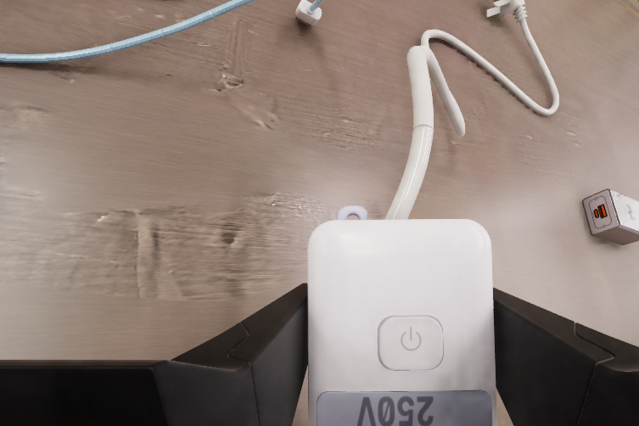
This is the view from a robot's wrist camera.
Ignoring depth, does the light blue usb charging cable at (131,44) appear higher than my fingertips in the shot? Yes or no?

Yes.

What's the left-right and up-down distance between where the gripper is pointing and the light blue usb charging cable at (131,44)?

Jog 4.7 inches left and 3.6 inches up.

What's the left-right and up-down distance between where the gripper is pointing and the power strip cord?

Jog 0.5 inches right and 2.8 inches up.

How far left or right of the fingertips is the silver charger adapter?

Best guess: 9.2 inches right.

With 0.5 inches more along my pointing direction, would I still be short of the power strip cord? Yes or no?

Yes.

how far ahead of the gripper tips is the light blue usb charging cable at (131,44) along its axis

3.4 inches.

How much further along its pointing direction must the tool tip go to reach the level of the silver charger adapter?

7.8 inches.

